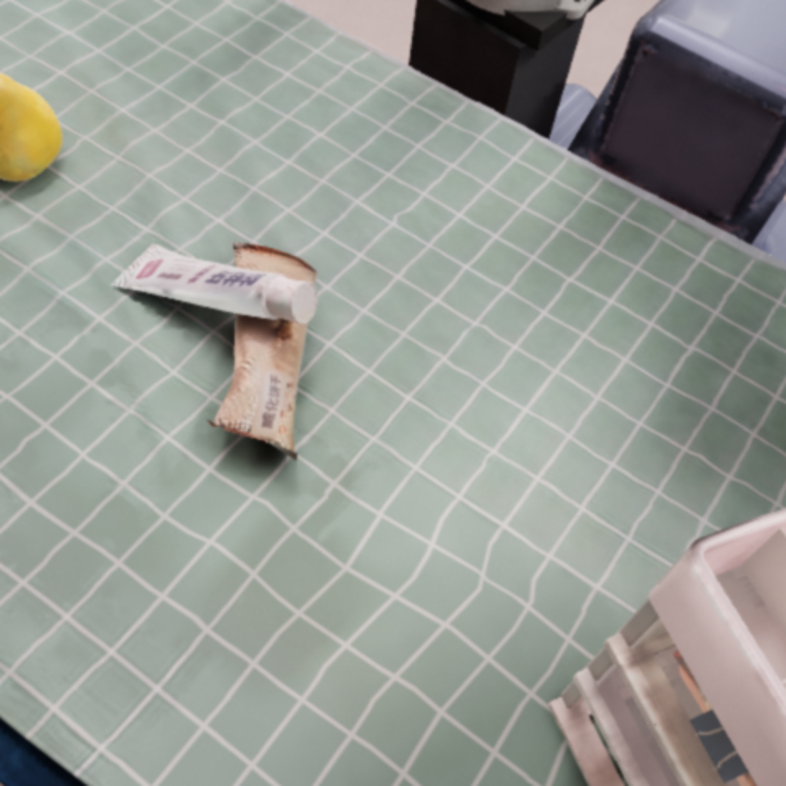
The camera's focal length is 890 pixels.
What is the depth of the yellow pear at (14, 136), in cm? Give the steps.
Real size: about 7.9 cm
Edge pixels: (14, 80), (14, 180)
Apparent size = 180 - 80 = 100 px
Distance = focal length * real size / apparent size = 890 * 7.9 / 100 = 70.3 cm
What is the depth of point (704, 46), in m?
0.923
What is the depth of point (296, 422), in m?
0.674
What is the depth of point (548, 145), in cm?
86.1
